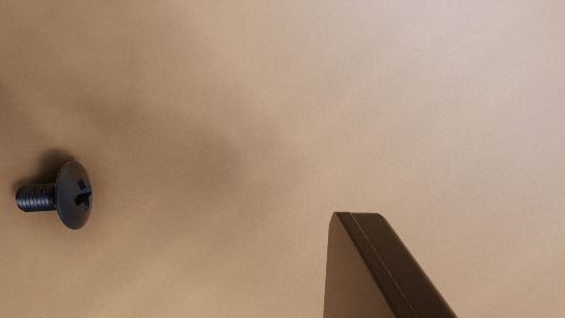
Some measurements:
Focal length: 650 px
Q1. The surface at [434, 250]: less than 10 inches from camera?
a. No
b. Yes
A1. b. Yes

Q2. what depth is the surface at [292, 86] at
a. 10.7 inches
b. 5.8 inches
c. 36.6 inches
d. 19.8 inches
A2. b. 5.8 inches

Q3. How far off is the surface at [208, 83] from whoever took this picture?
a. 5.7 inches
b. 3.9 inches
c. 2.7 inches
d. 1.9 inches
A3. a. 5.7 inches

